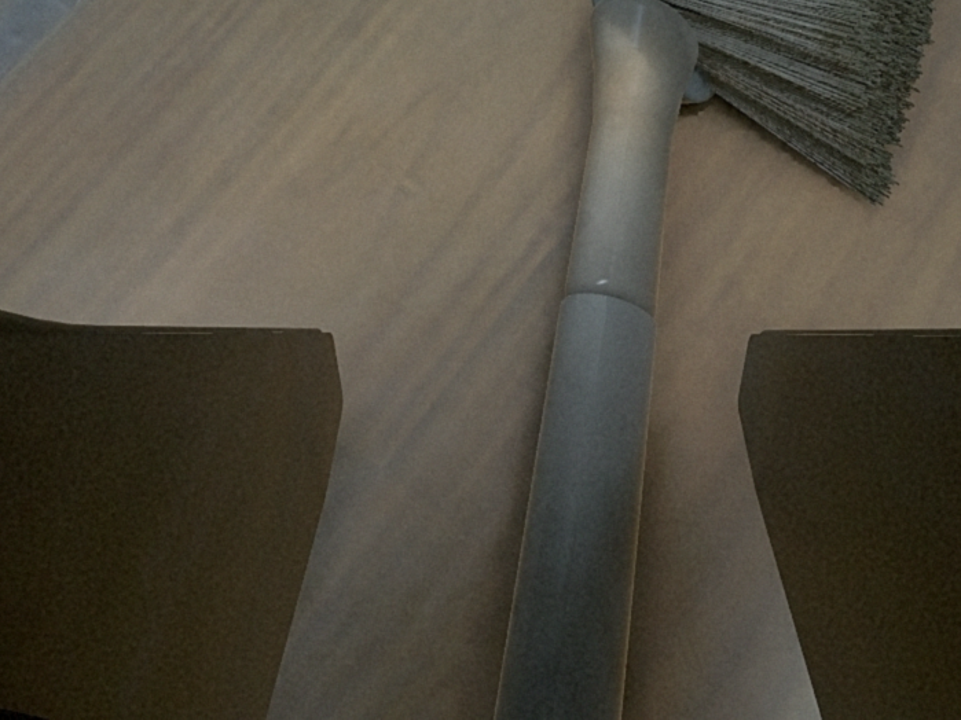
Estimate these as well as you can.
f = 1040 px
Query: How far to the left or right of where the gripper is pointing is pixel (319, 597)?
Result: Left 3.5 cm.
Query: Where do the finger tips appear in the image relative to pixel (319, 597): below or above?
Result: Above.
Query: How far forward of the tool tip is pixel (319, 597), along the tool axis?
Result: ~1.0 cm.
